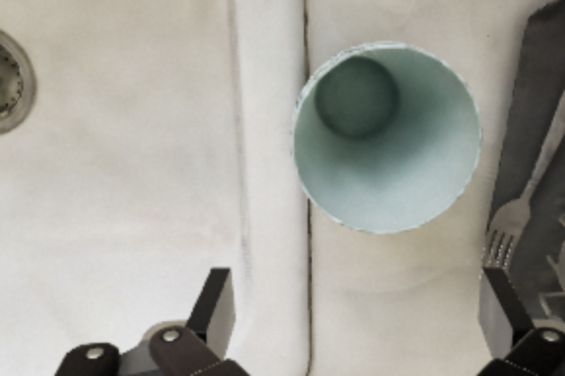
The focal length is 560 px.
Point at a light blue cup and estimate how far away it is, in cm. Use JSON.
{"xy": [402, 158], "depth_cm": 32.8}
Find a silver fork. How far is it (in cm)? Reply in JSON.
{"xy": [517, 215], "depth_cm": 40.4}
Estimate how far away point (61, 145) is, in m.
0.566
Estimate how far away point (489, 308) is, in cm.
18.0
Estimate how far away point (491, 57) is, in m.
0.389
